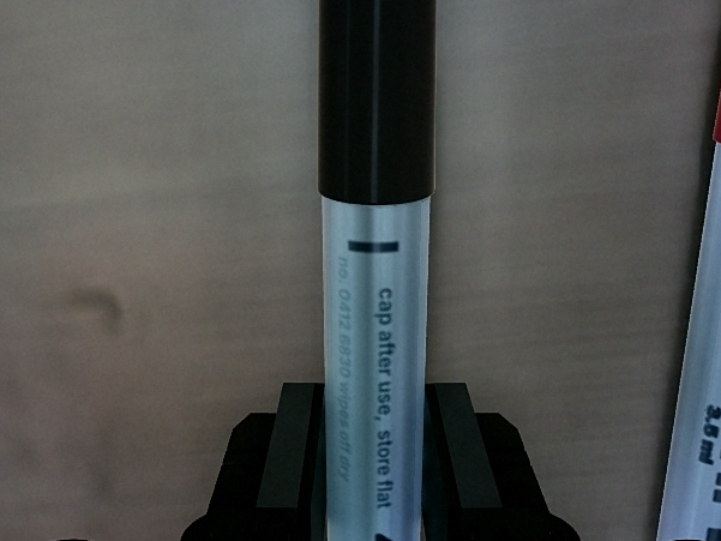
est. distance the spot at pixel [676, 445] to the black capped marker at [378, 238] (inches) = 3
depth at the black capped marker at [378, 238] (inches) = 4
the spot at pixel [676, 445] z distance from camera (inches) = 6
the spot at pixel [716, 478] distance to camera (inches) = 6
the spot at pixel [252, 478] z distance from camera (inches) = 5
